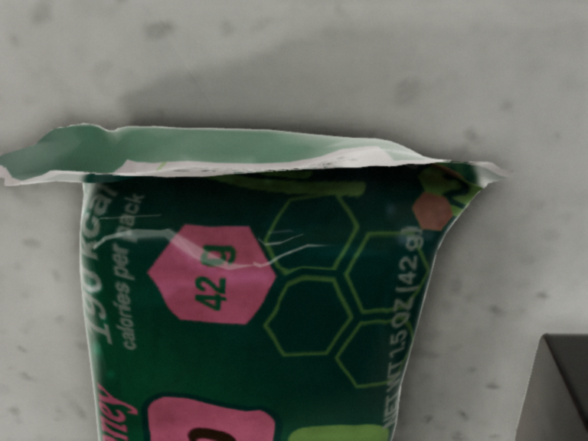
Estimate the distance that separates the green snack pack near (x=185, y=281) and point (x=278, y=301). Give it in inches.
~0.4 in.
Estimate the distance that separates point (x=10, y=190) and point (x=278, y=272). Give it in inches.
~1.7 in.
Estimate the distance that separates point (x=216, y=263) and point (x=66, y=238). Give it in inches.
~1.4 in.
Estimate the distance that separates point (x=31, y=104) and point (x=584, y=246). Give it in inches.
~3.1 in.
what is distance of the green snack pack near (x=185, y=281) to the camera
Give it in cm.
~7.5 cm.
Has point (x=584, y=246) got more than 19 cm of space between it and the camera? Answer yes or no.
No.
